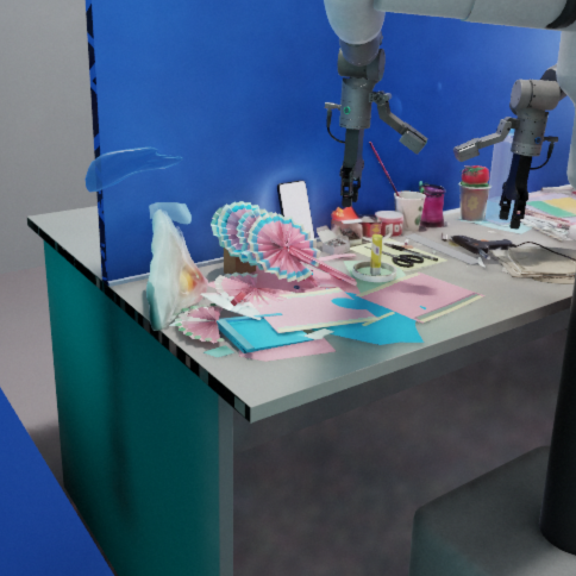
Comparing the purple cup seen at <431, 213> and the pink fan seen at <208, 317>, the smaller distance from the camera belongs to the pink fan.
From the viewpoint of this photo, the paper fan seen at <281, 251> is 1.36 m away.
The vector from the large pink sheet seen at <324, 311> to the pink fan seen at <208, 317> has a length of 0.20 m.
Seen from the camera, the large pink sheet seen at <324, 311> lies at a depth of 1.27 m.
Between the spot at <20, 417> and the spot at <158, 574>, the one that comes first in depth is the spot at <158, 574>.
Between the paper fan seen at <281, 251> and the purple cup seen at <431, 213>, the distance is 0.53 m.
